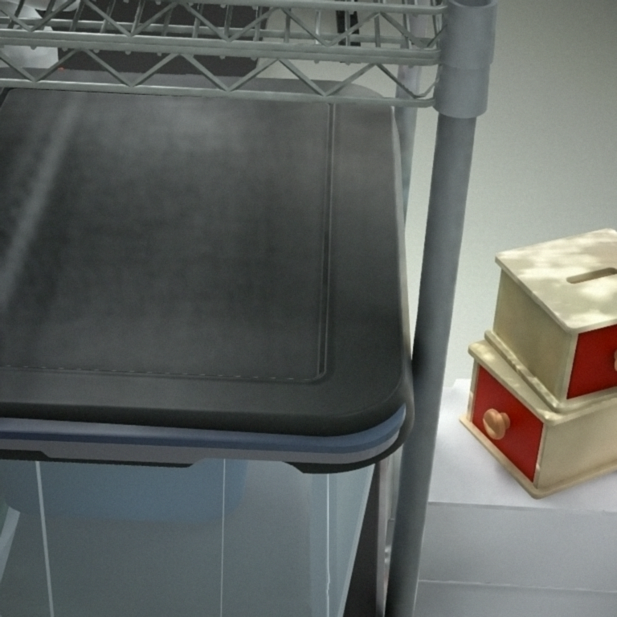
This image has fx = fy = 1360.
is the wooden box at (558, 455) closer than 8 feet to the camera yes
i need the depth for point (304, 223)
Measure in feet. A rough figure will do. around 4 feet
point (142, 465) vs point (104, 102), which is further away point (104, 102)
